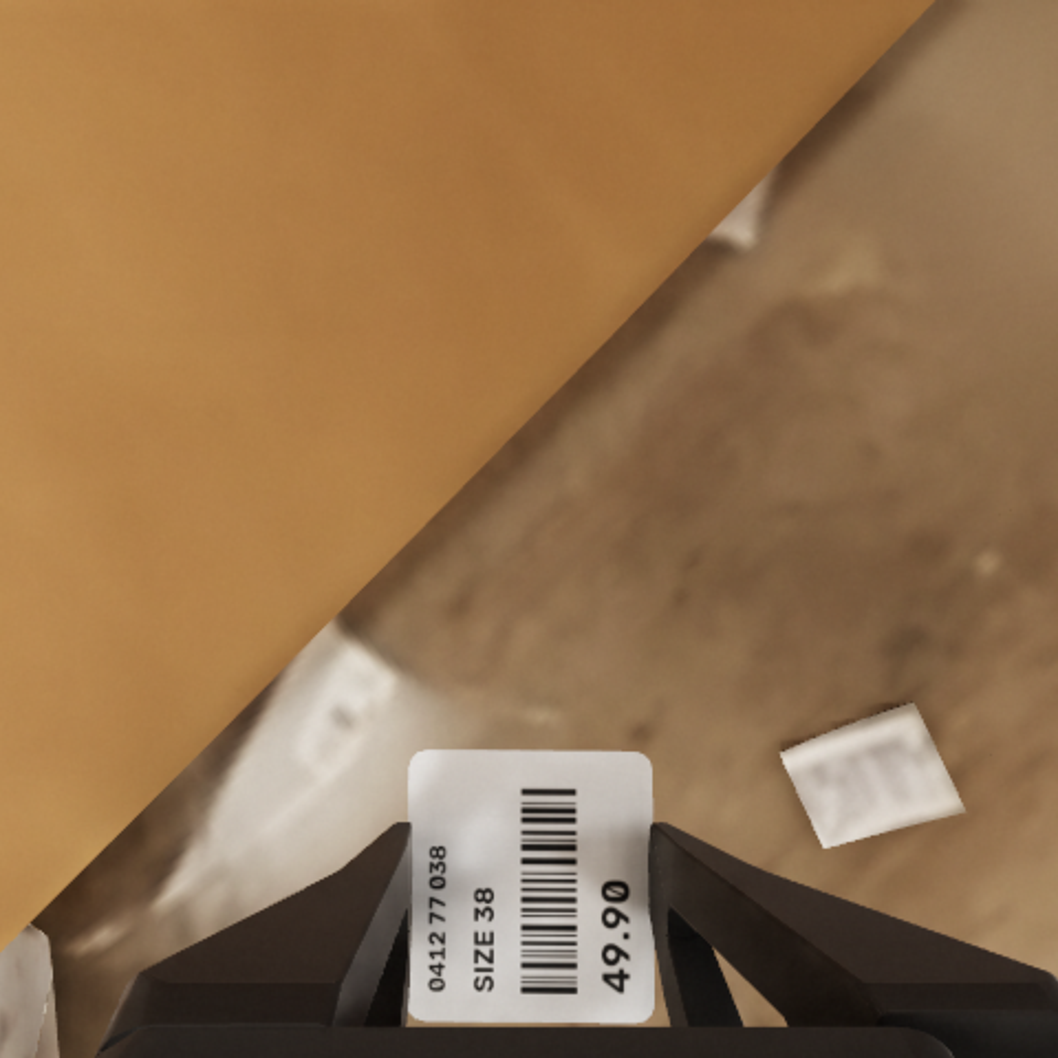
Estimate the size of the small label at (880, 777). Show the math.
Actual size ~ 4.0 cm
Edges: (805, 808), (938, 755)
Size in the image = sqrt((938 - 805)**2 + (808 - 755)**2) = 143 px
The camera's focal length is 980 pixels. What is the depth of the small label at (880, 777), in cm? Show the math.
Depth = focal length * actual size / size in the image = 980 * 4.0 / 143 = 27.4 cm
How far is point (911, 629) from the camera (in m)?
0.28
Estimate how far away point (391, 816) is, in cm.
27.7
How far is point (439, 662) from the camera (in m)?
0.28
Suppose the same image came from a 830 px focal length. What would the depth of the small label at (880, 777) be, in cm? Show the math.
Depth = focal length * actual size / size in the image = 830 * 4.0 / 143 = 23.2 cm
